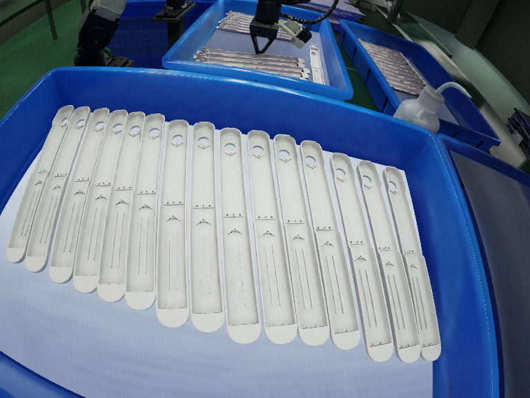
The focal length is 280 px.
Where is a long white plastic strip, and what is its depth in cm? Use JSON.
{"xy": [230, 203], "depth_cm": 28.4}
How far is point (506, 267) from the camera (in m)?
0.226
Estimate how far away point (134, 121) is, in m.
0.329
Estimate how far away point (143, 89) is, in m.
0.313
